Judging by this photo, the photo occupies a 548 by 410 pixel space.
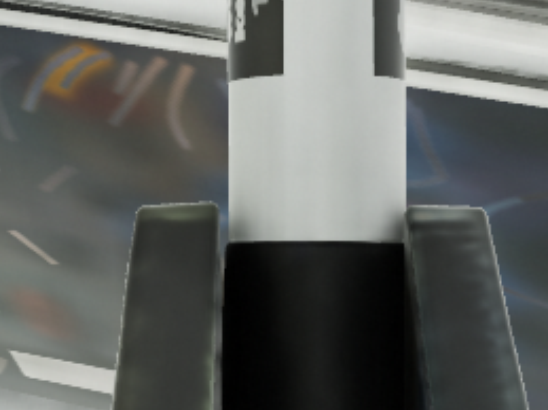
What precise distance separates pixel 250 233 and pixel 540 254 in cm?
20.2

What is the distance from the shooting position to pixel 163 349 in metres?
0.123

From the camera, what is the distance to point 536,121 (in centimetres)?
29.3

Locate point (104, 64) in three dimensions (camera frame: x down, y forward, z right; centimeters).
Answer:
(-2.7, 31.6, -3.3)

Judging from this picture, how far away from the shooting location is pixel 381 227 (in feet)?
0.451

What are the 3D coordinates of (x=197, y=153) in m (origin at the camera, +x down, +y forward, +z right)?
(-0.011, 0.336, -0.016)

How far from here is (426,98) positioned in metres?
0.296

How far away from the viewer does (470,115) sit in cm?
29.7

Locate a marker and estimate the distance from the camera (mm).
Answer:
(297, 170), 136 mm

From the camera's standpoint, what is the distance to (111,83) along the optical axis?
0.321 metres

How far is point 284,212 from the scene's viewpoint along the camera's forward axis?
0.136 meters

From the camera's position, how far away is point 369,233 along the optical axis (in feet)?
0.448

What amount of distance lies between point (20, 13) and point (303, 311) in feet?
0.626

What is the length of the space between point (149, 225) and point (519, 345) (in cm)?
24.6
